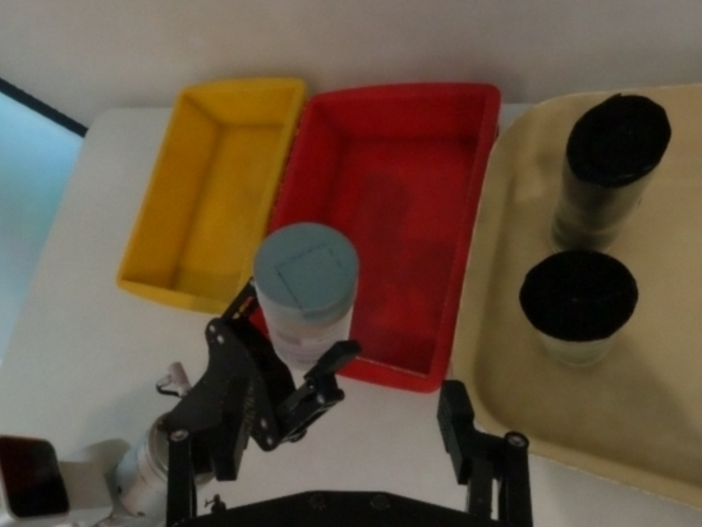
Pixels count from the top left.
<question>Estimate the true distance between the jar @ (x=302, y=356) and the point at (x=49, y=315). In cm, please. Format: JSON</question>
<answer>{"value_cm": 56.9}</answer>
<question>How far away does the point at (x=212, y=174) sit from the point where this was shot in cm? Format: JSON</question>
<answer>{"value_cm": 56.3}</answer>
<question>Give the depth of the point at (x=510, y=255) relative to the camera. In cm, please. Format: JSON</question>
<answer>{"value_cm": 38.4}</answer>
<question>Distance from the point at (x=510, y=255) to the point at (x=284, y=393) in cm? Format: JSON</question>
<answer>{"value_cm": 22.3}</answer>
<question>From the camera, how far is the jar @ (x=302, y=356) in cm? Format: JSON</question>
<answer>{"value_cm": 24.0}</answer>
<question>What distance is there between the point at (x=535, y=0) and the point at (x=697, y=40) in cm? Format: JSON</question>
<answer>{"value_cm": 11.1}</answer>
